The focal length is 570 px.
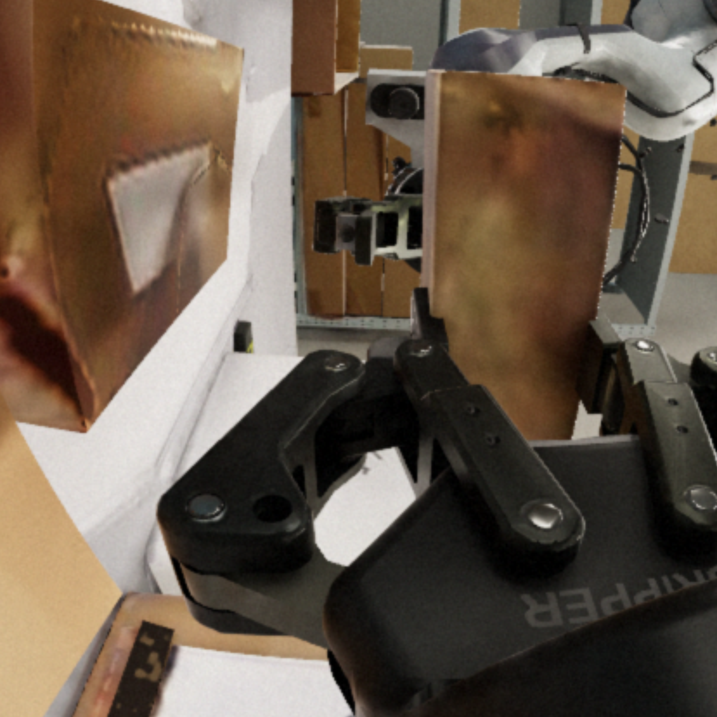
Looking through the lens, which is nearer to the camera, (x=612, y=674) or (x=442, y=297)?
(x=612, y=674)

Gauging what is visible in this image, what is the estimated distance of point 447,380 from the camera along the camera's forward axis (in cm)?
11.2

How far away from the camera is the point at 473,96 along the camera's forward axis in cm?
11.4

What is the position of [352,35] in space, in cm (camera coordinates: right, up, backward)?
(-2.7, 82.0, -129.5)

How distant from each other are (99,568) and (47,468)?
0.433 feet

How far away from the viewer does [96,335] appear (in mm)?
203

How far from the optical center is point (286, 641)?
31.9 centimetres

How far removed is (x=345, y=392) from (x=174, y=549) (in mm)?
48

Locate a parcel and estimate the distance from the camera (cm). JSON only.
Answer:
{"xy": [35, 96], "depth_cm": 14.2}

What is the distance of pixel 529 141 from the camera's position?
0.12 meters

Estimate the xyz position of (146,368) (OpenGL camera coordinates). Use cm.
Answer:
(-15.2, -1.0, -39.2)

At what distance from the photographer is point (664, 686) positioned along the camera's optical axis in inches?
1.32

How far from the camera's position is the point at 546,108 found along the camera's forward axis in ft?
0.37

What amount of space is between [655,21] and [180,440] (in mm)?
717

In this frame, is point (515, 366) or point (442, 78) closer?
point (442, 78)

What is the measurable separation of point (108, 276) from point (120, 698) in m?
0.24

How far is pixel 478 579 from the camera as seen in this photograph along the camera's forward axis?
73 mm

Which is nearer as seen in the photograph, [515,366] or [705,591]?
[705,591]
